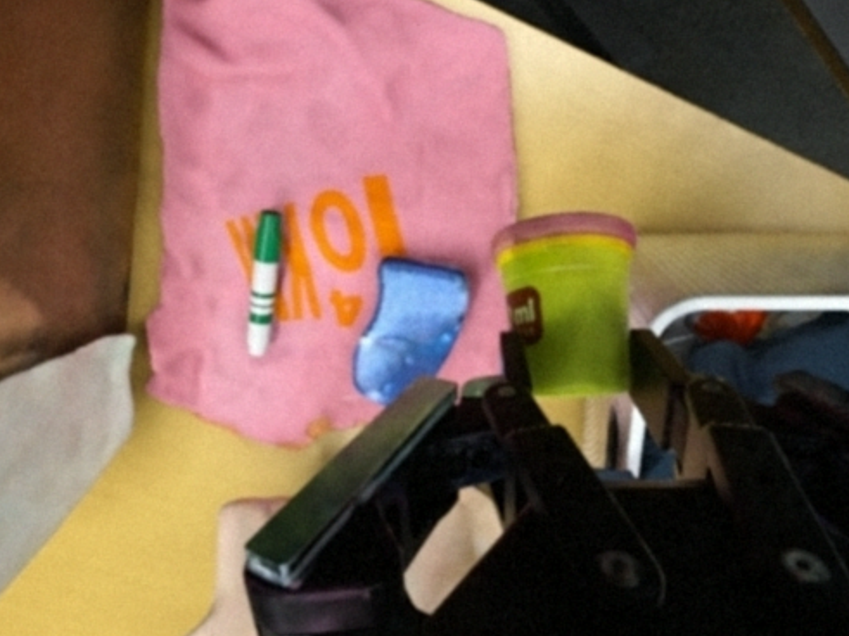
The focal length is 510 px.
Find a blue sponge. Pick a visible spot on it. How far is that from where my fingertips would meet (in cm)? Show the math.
Where the fingertips would meet: at (575, 357), depth ≈ 17.2 cm
Blue sponge: at (393, 341), depth ≈ 39.0 cm
Forward = object depth − fingertip depth = 39.0 − 17.2 = 21.8 cm
Right of the fingertips ≈ -9.2 cm
Down from the fingertips ≈ 1.2 cm
Distance = √(forward² + right² + down²) = √(21.8² + (-9.2)² + 1.2²) = 23.7 cm
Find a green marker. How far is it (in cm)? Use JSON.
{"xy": [261, 282], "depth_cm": 39.1}
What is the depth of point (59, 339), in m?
0.358
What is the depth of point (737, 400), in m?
0.119
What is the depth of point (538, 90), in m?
0.362
